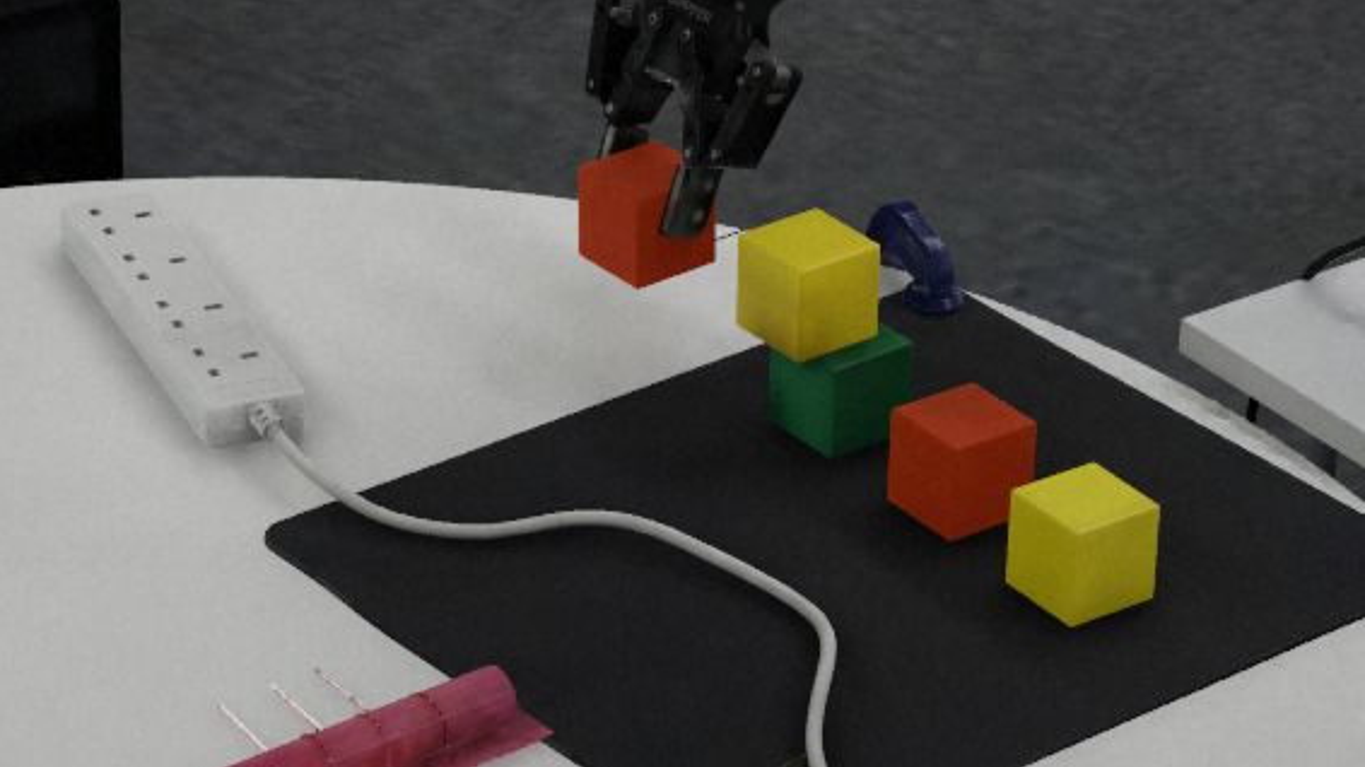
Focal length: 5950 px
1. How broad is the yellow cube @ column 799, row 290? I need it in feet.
Around 0.2 feet across.
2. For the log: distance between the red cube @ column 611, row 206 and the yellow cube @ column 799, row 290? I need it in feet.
Close to 0.5 feet.
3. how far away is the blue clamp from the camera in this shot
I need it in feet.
The camera is 9.9 feet from the blue clamp.
